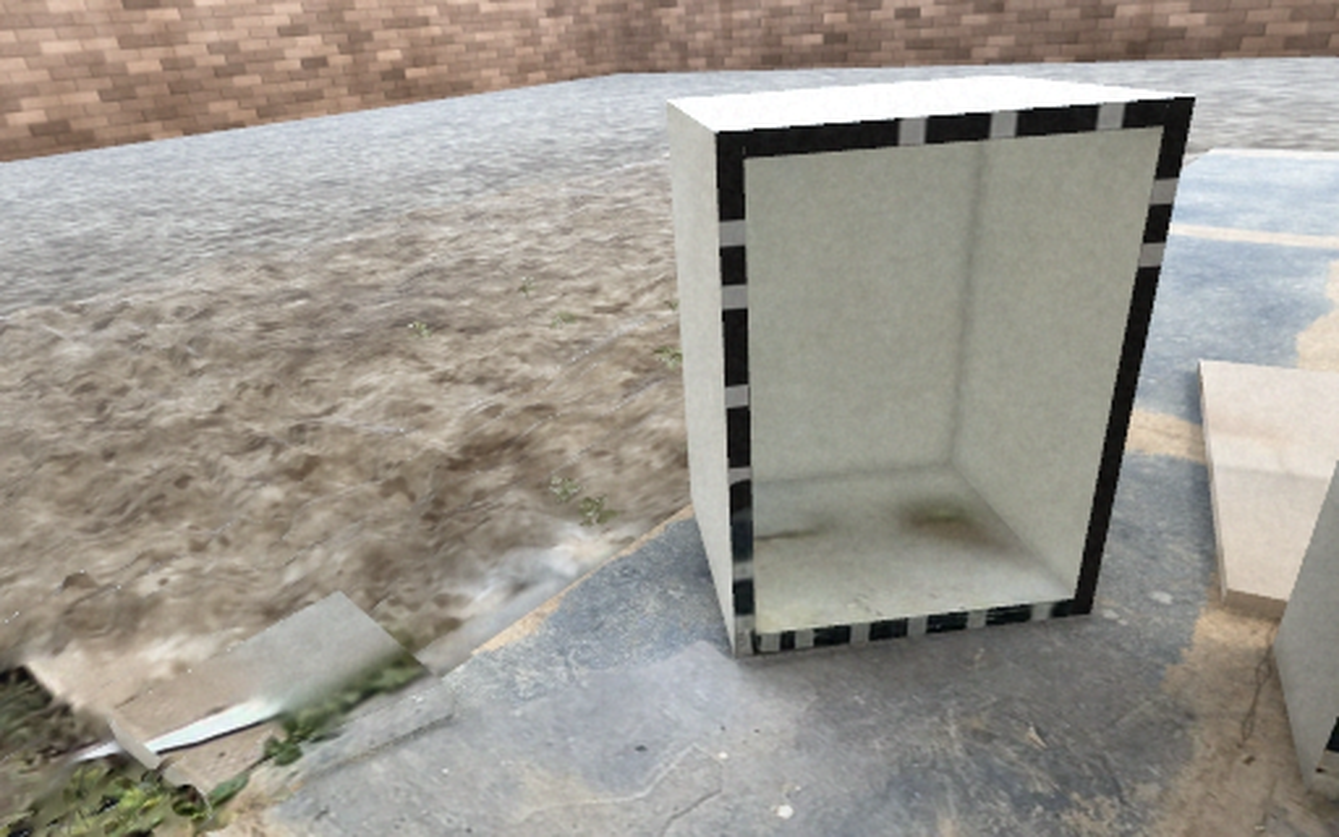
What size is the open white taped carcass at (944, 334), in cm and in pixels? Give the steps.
True size ~ 47.0 cm
Endpoints: (928, 81), (963, 629)
Size in the image = sqrt((963 - 928)**2 + (629 - 81)**2) = 549 px
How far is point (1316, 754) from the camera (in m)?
0.567
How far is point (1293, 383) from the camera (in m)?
1.096
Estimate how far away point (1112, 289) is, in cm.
64.0
